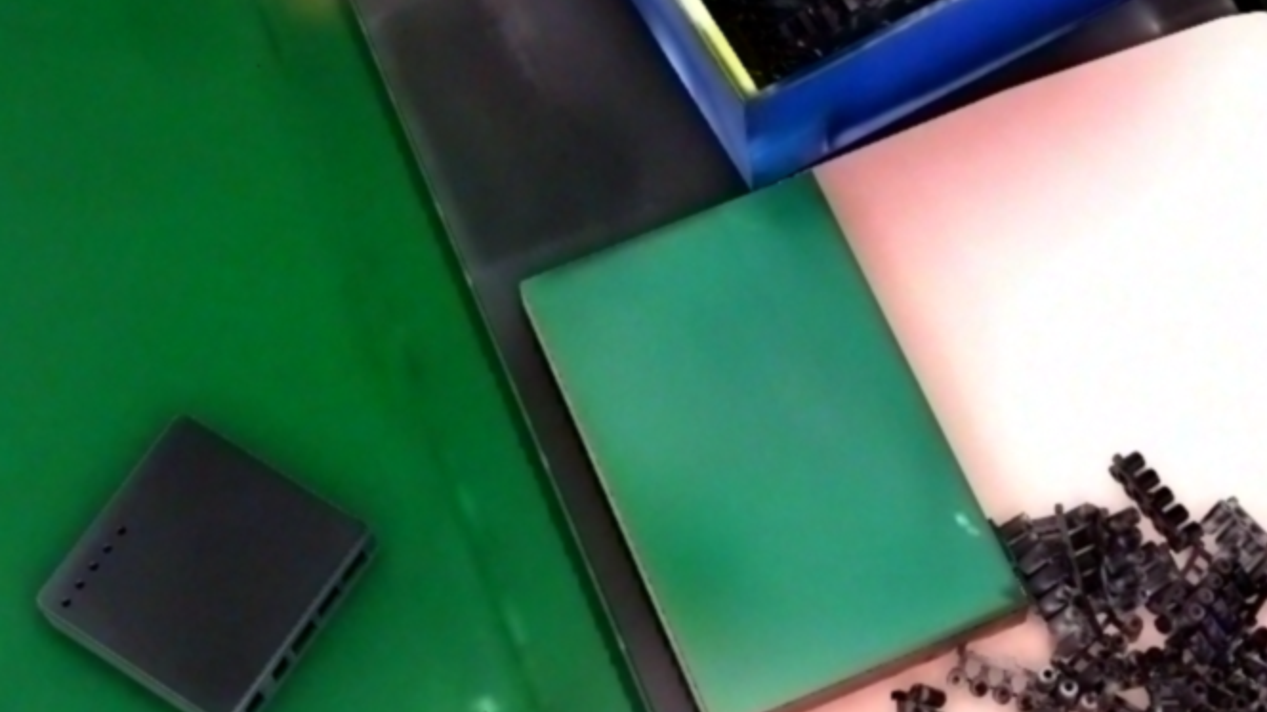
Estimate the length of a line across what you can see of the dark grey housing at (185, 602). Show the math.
Real span ≈ 11.4 cm
Endpoints: (132, 677), (281, 471)
Span in pixels = √((281 - 132)² + (677 - 471)²) = 254 px
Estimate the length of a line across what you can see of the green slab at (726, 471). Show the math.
Real span ≈ 14.5 cm
Endpoints: (616, 520), (921, 387)
Span in pixels = √((921 - 616)² + (520 - 387)²) = 333 px
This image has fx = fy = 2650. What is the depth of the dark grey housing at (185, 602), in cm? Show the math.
Depth = focal length × real span / span in pixels = 2650 × 11.4 / 254 = 118.9 cm
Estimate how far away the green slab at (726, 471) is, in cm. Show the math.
Depth = focal length × real span / span in pixels = 2650 × 14.5 / 333 = 115.4 cm
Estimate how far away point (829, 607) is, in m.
1.113
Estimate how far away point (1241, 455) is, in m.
1.156
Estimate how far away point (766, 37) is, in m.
1.200
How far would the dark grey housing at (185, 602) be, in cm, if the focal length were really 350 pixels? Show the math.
Depth = focal length × real span / span in pixels = 350 × 11.4 / 254 = 15.7 cm
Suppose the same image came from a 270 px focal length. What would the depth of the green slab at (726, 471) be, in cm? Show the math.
Depth = focal length × real span / span in pixels = 270 × 14.5 / 333 = 11.8 cm
